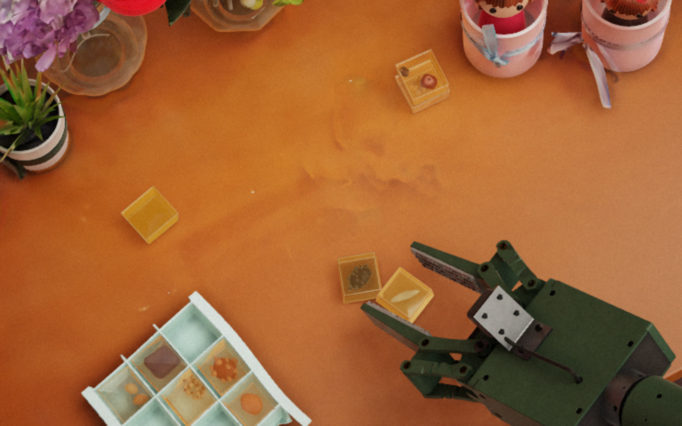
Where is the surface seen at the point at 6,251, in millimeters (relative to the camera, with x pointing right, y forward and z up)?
(-248, 1446, -29)

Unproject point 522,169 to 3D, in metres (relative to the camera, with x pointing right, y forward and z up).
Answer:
(0.134, 1.444, 0.033)

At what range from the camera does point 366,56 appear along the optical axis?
147.9 cm

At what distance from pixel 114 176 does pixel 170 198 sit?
0.046 metres

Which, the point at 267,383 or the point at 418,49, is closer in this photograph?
the point at 267,383

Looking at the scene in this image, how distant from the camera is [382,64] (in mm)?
1477

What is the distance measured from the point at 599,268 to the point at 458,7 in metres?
0.232

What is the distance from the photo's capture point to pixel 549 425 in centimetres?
121.2

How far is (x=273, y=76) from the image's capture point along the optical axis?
1478 mm

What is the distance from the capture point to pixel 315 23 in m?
1.490

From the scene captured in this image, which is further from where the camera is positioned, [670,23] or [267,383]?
[670,23]

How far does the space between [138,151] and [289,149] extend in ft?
0.371

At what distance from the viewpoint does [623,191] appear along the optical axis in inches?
56.44

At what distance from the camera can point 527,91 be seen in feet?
4.799

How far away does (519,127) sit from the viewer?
145.4 centimetres

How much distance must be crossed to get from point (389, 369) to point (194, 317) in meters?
0.146
